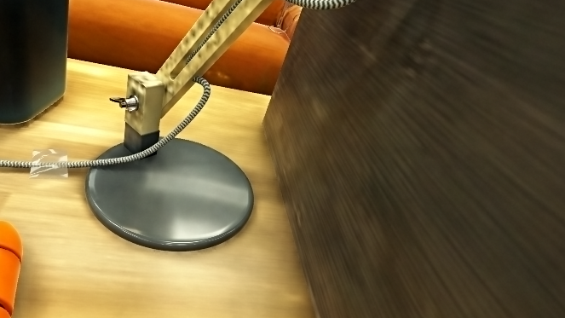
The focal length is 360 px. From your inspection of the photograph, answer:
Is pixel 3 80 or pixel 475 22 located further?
pixel 3 80

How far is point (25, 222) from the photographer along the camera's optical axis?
0.236 m

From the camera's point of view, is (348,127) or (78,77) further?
(78,77)

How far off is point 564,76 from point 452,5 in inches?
2.82

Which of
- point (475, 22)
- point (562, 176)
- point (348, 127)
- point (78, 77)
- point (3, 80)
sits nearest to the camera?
point (562, 176)

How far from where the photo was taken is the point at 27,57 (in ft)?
0.942

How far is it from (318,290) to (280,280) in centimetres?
2.9

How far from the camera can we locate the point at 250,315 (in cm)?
24.1

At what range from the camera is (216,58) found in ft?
0.870

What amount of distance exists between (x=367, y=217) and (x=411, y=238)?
0.038 meters

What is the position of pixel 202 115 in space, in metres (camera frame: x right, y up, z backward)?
(-0.104, 0.055, -0.445)

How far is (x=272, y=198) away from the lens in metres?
0.351

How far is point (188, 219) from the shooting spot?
0.279 m

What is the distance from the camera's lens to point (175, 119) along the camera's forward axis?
16.38 inches

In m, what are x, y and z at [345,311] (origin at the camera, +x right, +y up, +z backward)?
(0.036, -0.092, -0.225)

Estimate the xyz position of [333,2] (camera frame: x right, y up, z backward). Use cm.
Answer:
(2.5, 8.2, -19.2)

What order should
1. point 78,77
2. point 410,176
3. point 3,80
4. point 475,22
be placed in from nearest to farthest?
point 475,22 → point 410,176 → point 3,80 → point 78,77

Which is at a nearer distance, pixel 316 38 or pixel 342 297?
pixel 342 297

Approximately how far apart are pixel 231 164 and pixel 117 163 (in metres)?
0.112

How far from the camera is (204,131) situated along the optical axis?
16.32 inches

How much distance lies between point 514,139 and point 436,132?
39 mm

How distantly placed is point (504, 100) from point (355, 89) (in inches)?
4.57

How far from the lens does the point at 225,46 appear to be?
0.832 feet
